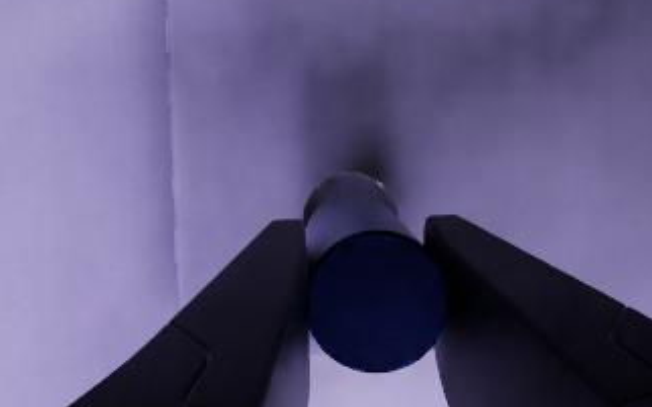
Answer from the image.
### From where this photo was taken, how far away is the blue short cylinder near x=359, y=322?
About 0.092m

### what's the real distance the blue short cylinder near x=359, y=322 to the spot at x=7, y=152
About 0.093m

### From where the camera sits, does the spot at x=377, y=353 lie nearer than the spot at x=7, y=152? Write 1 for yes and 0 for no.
1

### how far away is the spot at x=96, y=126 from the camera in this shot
About 0.157m

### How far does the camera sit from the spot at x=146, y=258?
About 0.160m

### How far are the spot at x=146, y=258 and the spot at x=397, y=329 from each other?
About 0.079m

